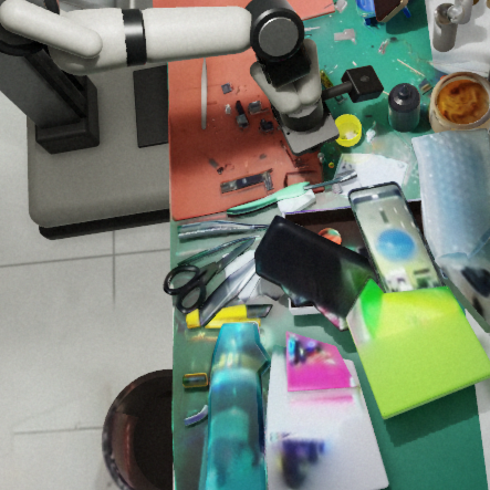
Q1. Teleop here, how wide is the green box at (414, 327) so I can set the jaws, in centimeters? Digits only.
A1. 14

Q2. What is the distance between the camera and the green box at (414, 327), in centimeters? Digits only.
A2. 102

